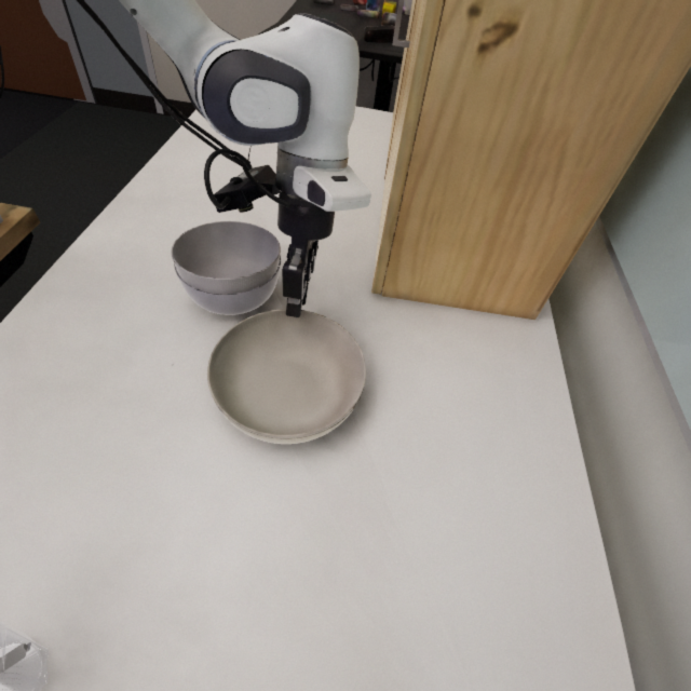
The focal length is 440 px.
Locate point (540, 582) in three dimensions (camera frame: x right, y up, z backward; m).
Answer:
(0.229, -0.278, -0.518)

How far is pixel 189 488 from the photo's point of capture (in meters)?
0.549

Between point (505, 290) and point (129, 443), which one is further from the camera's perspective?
point (505, 290)

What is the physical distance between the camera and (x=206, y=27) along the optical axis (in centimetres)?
49.9

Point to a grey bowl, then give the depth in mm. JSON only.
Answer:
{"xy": [219, 258], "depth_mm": 781}

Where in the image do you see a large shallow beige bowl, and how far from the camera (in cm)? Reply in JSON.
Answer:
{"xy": [317, 367], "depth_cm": 67.1}

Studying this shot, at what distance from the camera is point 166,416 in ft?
2.001

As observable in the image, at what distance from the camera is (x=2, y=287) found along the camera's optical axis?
5.533 ft

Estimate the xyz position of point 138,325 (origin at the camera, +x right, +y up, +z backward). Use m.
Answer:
(-0.331, 0.032, -0.708)

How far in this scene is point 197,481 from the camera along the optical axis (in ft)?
1.825

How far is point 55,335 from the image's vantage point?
0.680 meters

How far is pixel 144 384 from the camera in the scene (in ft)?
2.094

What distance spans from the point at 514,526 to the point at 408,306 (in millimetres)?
395

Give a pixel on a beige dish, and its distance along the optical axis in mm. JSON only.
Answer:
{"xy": [282, 441], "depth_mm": 557}

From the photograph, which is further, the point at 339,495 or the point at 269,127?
the point at 339,495

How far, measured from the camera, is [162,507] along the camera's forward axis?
0.531 m

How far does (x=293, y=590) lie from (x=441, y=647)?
0.168 meters

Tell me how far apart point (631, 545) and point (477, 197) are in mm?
521

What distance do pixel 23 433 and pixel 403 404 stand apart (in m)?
0.513
